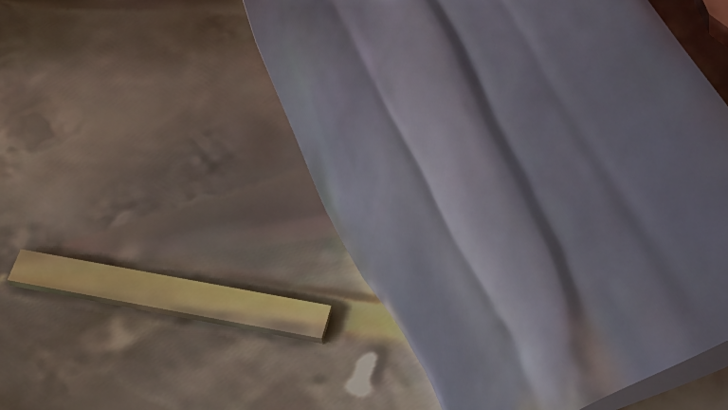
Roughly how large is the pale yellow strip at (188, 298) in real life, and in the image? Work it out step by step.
True size: about 18.3 cm
Edge pixels: (13, 267), (327, 324)
Size in pixels = sqrt((327 - 13)^2 + (324 - 267)^2) = 319 px
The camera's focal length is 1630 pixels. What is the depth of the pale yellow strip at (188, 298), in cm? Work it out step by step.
Depth = focal length * true size / size in pixels = 1630 * 18.3 / 319 = 93.5 cm
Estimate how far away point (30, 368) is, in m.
0.89
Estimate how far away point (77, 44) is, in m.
1.02
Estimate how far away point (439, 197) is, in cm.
87.5
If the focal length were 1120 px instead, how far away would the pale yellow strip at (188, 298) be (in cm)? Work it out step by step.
Depth = focal length * true size / size in pixels = 1120 * 18.3 / 319 = 64.3 cm
